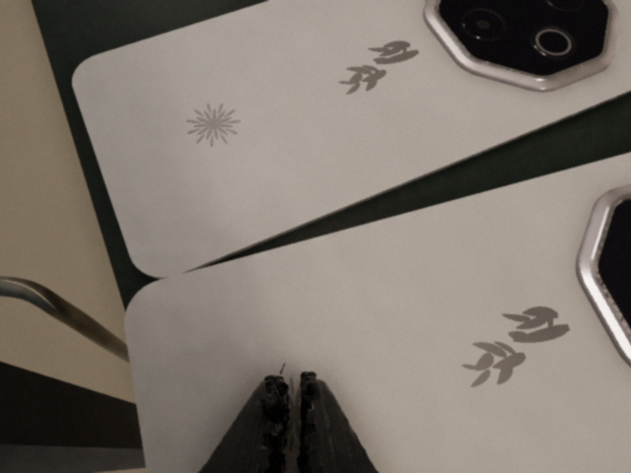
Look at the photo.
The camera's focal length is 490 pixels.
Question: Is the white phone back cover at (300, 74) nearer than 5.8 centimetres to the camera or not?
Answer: No.

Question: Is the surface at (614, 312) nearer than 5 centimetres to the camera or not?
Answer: No.

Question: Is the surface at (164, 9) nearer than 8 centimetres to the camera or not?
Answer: No.

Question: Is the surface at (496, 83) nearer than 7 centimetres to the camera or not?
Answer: No.

